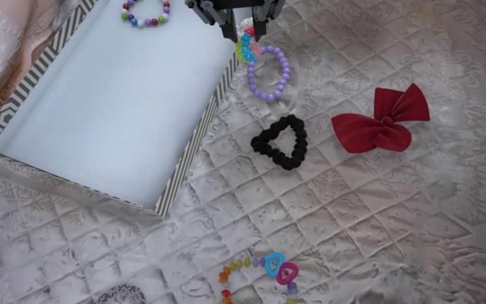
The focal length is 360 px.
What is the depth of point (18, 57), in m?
0.477
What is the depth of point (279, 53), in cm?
46.5
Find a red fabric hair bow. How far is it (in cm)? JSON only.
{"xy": [387, 134], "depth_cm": 39.0}
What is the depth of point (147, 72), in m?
0.477
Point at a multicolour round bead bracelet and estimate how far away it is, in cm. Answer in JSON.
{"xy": [142, 23], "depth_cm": 50.5}
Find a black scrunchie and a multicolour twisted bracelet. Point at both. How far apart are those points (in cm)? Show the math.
Black scrunchie: pixel (281, 125), depth ≈ 41.7 cm
Multicolour twisted bracelet: pixel (243, 57), depth ≈ 39.0 cm
Gap across the image ≈ 8.4 cm
Depth gap = 41.7 - 39.0 = 2.7 cm
Straight-line distance = √(gap across the image² + depth gap²) = √(8.4² + 2.7²) = 8.8 cm
